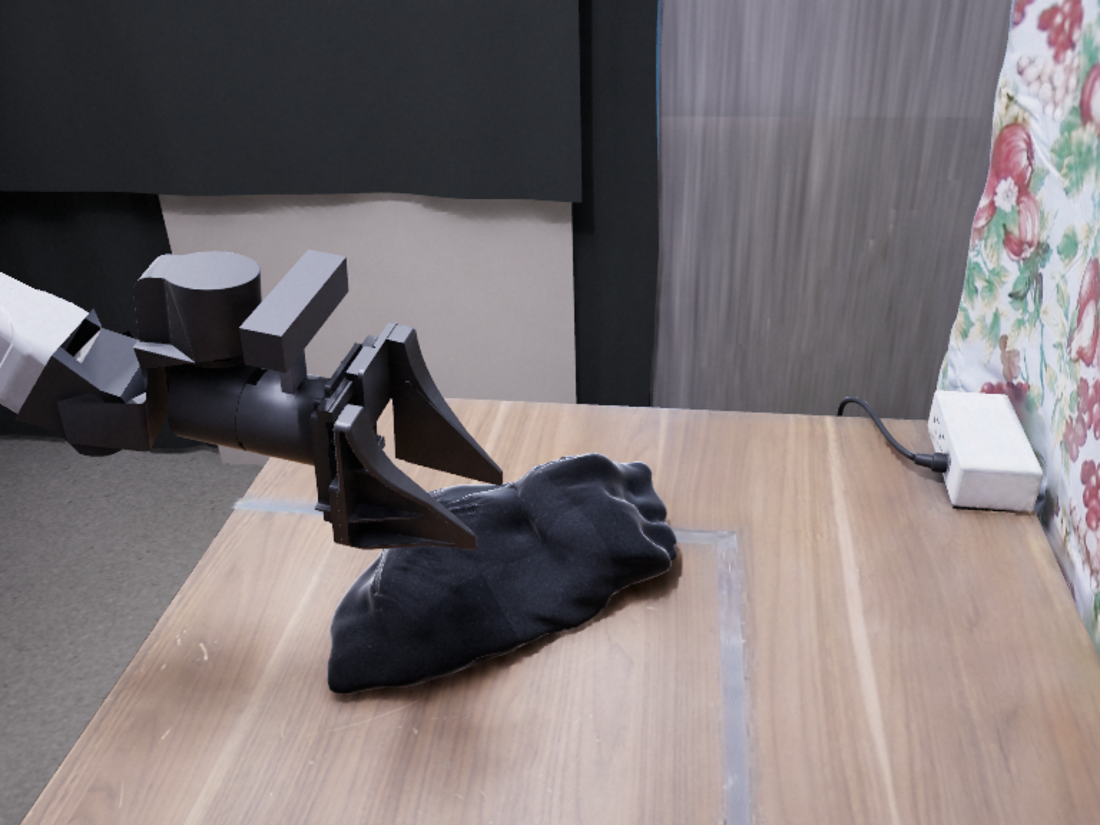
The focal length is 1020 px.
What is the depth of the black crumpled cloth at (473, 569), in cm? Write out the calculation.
Actual size: about 29.6 cm
Edges: (332, 621), (663, 501)
Apparent size = sqrt((663 - 332)^2 + (621 - 501)^2) = 352 px
Distance = focal length * actual size / apparent size = 1020 * 29.6 / 352 = 85.8 cm
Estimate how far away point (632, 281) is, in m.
2.253
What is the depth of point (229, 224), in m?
2.280
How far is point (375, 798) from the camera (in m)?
0.681
